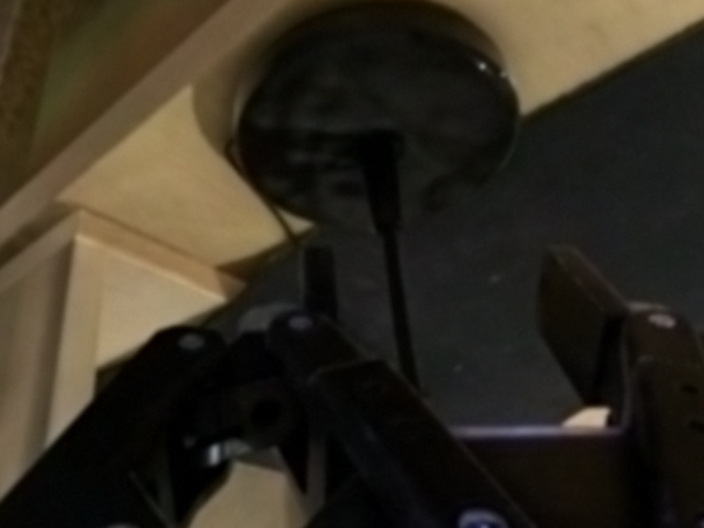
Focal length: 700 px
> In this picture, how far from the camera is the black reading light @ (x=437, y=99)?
27.7 cm
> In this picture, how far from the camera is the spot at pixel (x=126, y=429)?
9.3 cm
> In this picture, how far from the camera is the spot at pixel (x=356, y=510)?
8.5 cm
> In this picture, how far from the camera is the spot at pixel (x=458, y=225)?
39.2 cm
